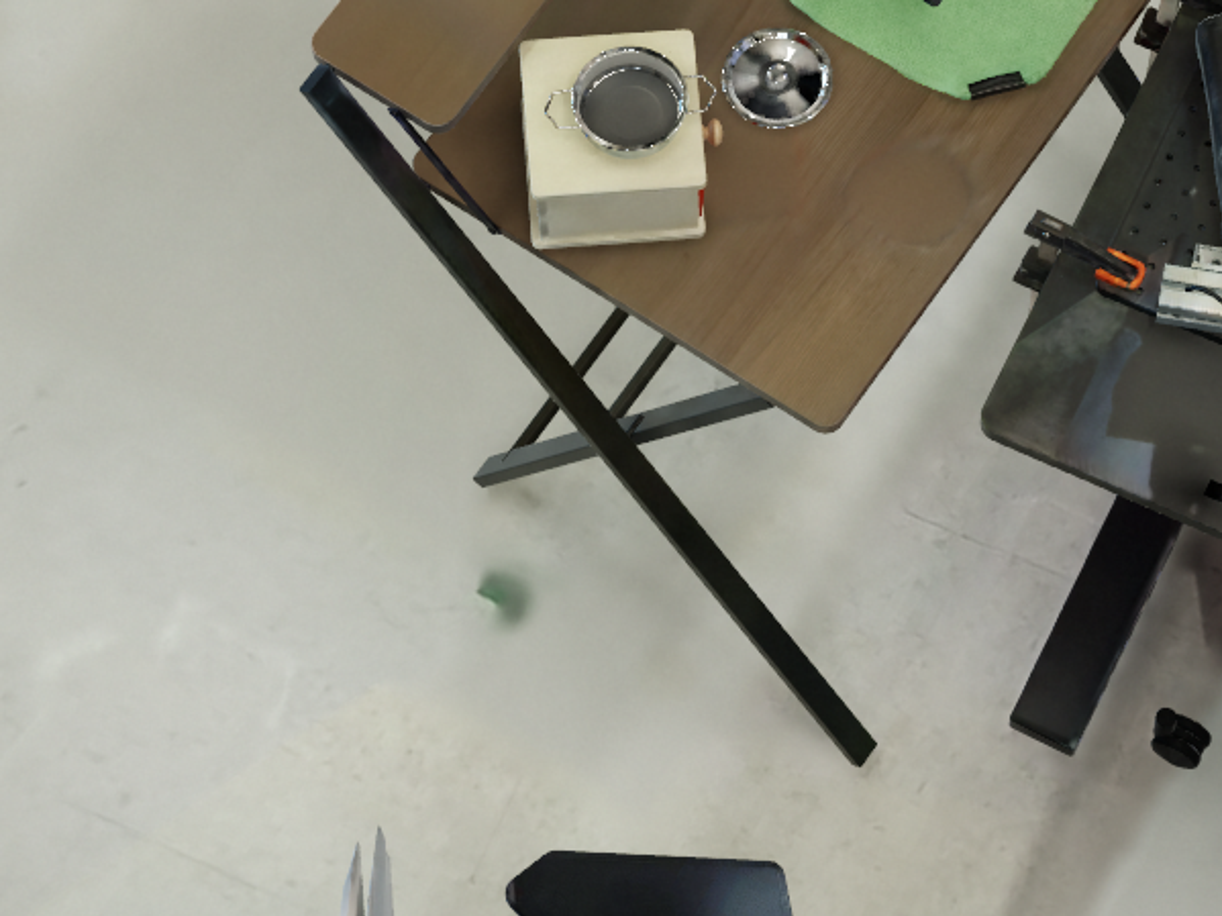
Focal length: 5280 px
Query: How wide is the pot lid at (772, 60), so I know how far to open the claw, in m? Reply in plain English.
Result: I'd put it at 0.10m.
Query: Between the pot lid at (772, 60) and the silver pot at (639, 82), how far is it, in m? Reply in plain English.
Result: Around 0.17m.
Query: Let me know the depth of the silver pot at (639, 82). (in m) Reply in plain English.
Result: 4.51m from the camera.
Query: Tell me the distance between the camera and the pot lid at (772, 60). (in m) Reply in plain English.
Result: 4.64m, roughly.
